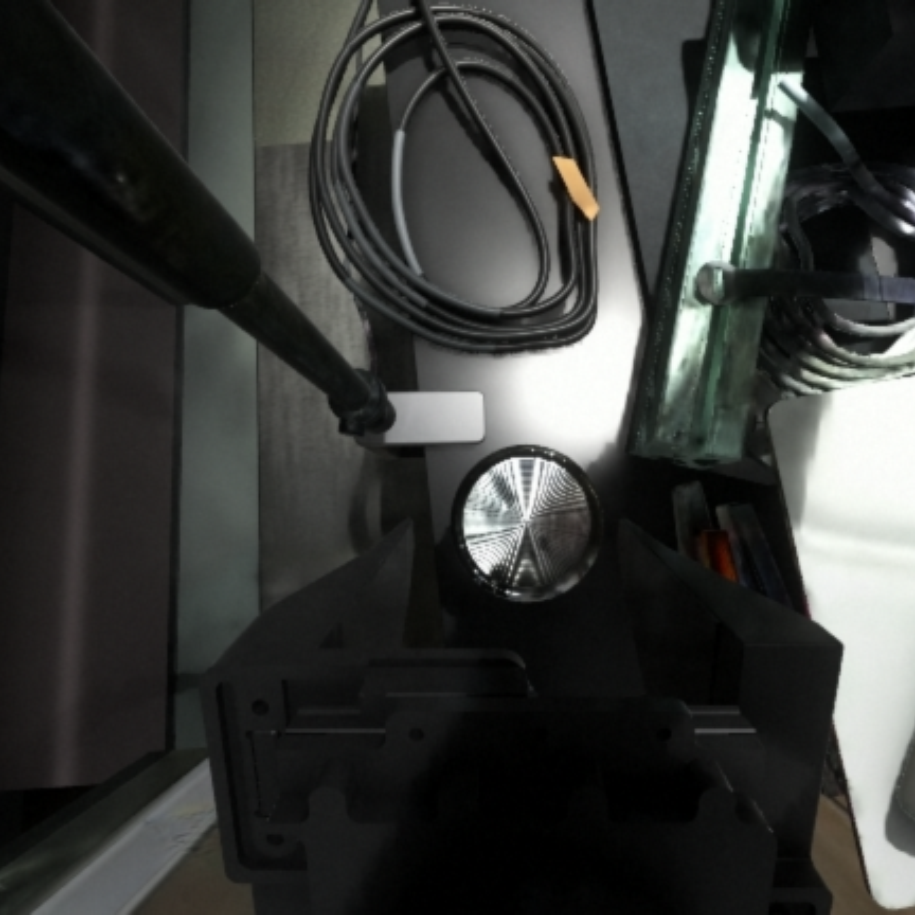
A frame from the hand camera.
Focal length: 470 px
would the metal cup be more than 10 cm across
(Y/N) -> N
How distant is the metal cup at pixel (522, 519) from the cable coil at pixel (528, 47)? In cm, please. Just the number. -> 28.3
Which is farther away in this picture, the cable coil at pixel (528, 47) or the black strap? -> cable coil
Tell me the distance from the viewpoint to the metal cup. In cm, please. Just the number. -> 17.9
